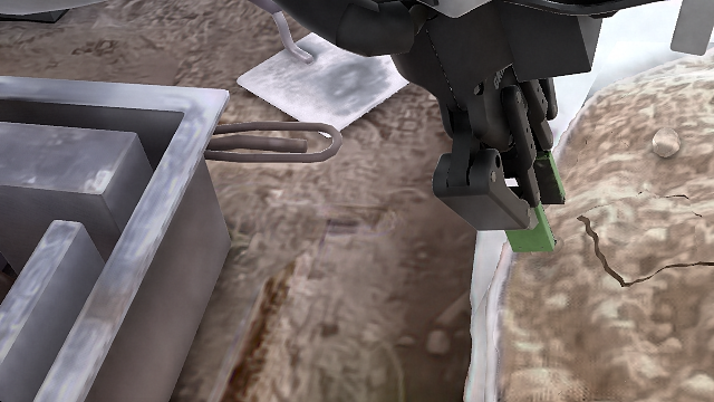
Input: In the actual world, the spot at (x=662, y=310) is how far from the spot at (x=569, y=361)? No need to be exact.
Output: approx. 2 inches
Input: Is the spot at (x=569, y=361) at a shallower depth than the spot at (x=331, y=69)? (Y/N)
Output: Y
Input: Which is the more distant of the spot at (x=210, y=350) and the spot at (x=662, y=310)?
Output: the spot at (x=210, y=350)
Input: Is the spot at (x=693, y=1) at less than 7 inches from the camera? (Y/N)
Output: N
